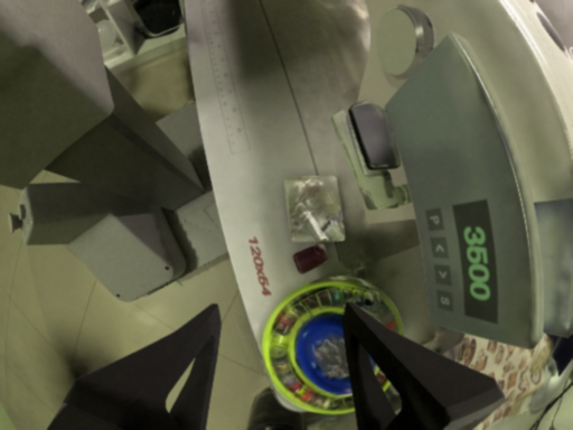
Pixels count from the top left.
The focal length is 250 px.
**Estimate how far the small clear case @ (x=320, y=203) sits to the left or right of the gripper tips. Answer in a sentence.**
The left-right offset of the small clear case @ (x=320, y=203) with respect to the end effector is 3.8 cm right.

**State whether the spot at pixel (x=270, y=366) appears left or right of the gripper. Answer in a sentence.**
Compared with the jaws, the spot at pixel (x=270, y=366) is off to the left.

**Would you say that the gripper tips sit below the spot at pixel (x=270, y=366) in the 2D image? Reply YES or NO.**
NO.

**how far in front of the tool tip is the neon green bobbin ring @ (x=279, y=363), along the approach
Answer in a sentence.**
Measured along the approach axis, the fingertips are short of the neon green bobbin ring @ (x=279, y=363) by 6.5 cm.

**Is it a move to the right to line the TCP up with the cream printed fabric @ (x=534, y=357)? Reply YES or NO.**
YES

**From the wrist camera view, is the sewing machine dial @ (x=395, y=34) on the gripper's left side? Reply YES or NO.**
NO

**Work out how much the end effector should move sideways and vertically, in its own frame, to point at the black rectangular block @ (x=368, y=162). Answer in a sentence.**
Aligning the claw with the black rectangular block @ (x=368, y=162) in the end effector's frame takes 5.2 cm right and 6.0 cm up.

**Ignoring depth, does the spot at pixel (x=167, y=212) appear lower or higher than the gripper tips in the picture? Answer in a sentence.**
In the picture, the spot at pixel (x=167, y=212) appears higher than the gripper tips.

